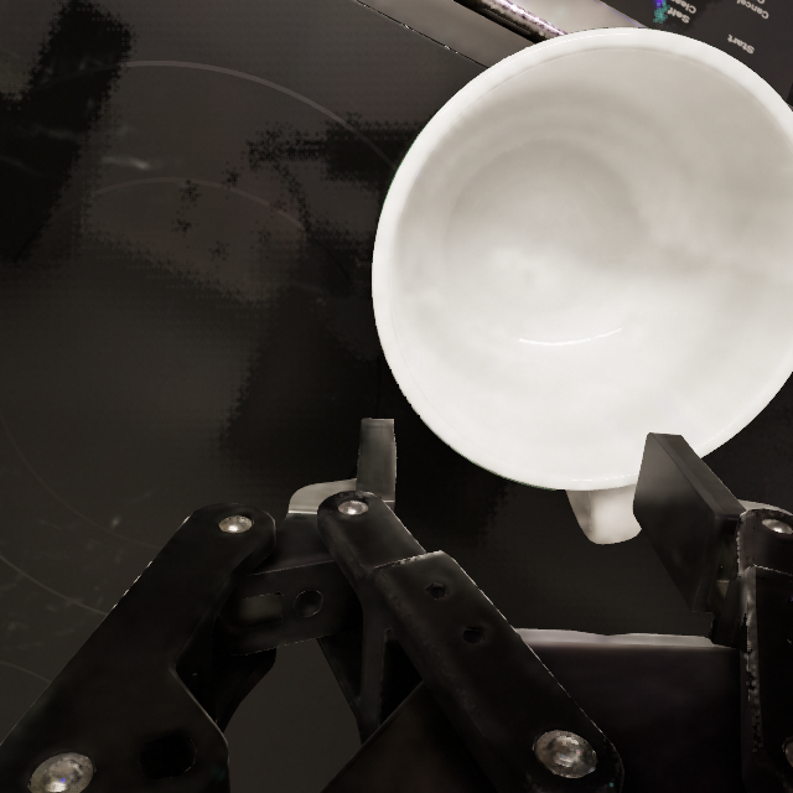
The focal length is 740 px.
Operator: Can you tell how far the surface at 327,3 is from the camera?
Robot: 253 millimetres.
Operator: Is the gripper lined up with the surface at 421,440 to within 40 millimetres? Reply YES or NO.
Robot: NO.
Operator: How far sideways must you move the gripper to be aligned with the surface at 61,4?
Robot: Left 140 millimetres.
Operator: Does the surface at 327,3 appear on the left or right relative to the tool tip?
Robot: Left.
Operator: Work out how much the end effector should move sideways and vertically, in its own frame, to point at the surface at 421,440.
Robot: Left 16 millimetres / down 51 millimetres.
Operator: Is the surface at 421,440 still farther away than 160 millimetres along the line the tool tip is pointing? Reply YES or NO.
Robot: NO.
